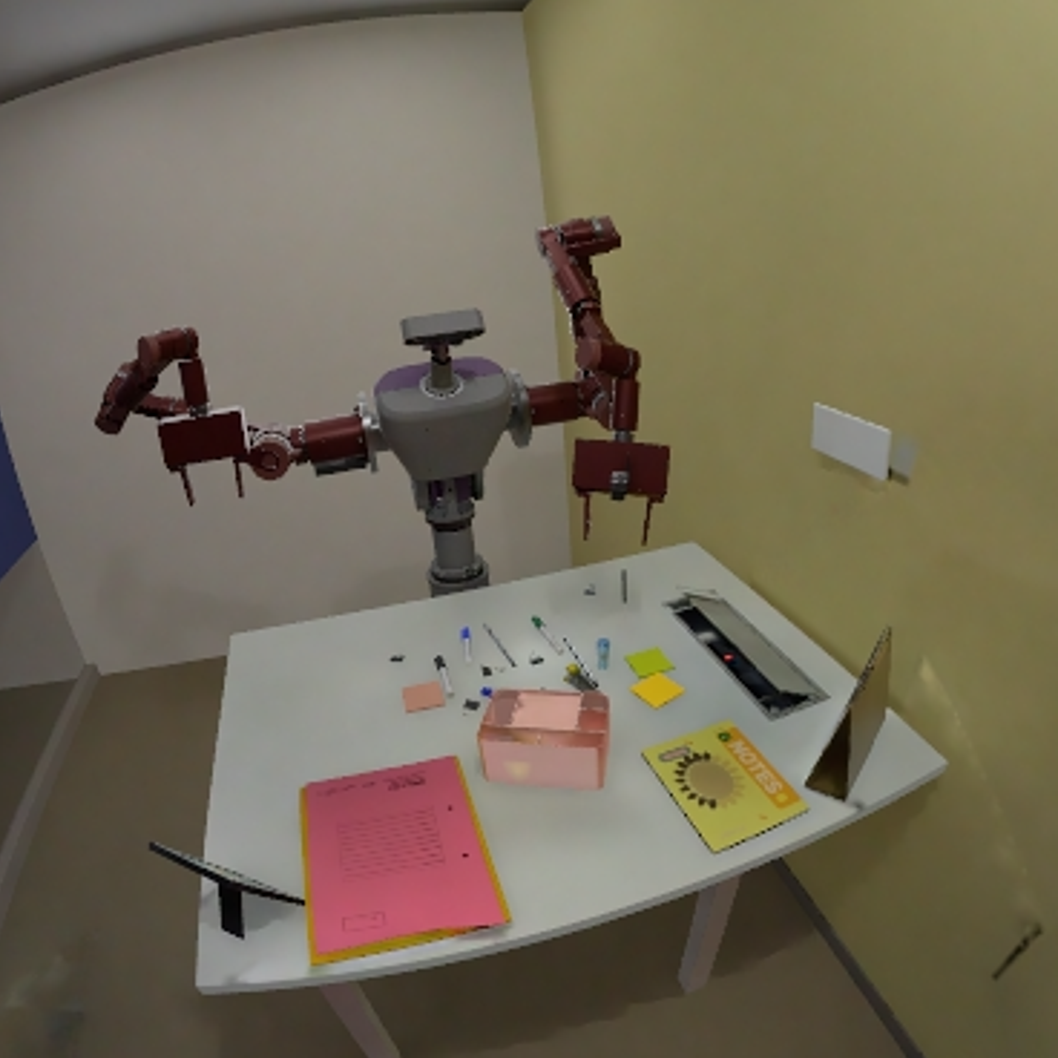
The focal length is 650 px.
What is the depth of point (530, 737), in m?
0.982
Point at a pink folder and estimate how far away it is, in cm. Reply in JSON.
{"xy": [363, 881], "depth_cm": 81.0}
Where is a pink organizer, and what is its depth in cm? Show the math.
Position in the image: (516, 725)
Endpoints: (477, 735), (609, 741)
Apparent span = √((609 - 477)² + (741 - 735)²) = 132 px
Real span ≈ 20.8 cm
Depth = focal length · real span / apparent span = 650 · 20.8 / 132 = 102.4 cm
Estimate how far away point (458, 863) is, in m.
0.830
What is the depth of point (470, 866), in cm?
82.3
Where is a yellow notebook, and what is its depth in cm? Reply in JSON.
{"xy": [708, 783], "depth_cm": 91.2}
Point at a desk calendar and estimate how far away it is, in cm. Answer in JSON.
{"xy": [843, 743], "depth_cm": 93.4}
